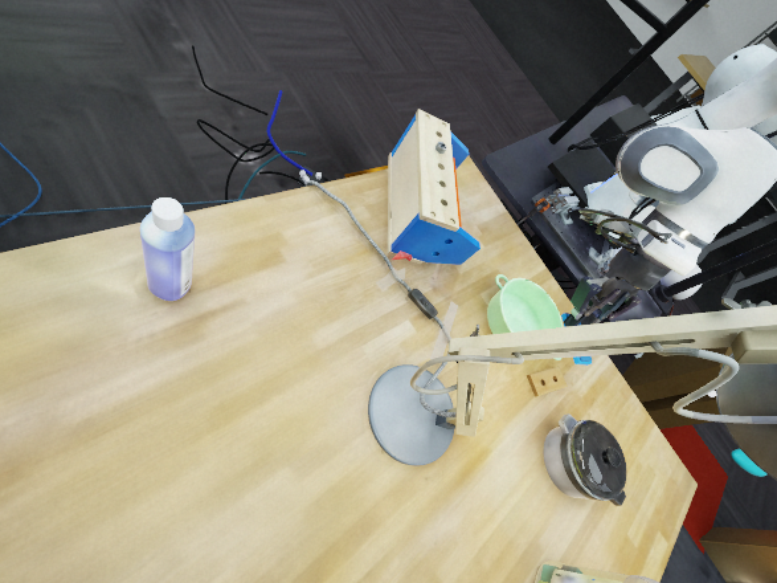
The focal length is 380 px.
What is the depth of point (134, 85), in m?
1.467
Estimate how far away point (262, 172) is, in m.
1.563
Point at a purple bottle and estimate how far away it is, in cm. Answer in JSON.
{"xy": [164, 280], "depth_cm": 43.5}
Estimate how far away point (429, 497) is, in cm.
53.6
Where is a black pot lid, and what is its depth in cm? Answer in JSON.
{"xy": [606, 473], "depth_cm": 60.0}
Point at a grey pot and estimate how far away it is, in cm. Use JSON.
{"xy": [553, 443], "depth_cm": 64.4}
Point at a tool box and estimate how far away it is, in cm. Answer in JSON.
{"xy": [429, 227], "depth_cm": 61.1}
